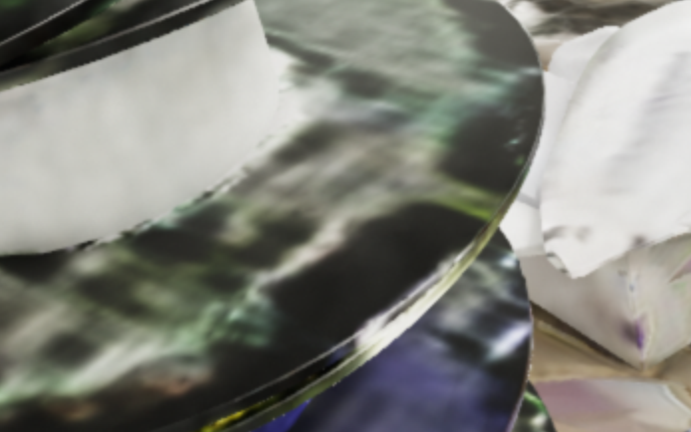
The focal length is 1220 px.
How far away from the viewer does the point at (381, 106) sit? Answer: In this image, the depth of the point at (381, 106) is roughly 272 millimetres.
What's the z-distance of the point at (494, 299) from the camera? Answer: From where the picture was taken, the point at (494, 299) is about 319 millimetres away.
What is the Euclidean distance between the point at (381, 106) and the point at (164, 321)? Answer: As the crow flies, the point at (381, 106) to the point at (164, 321) is 76 millimetres.
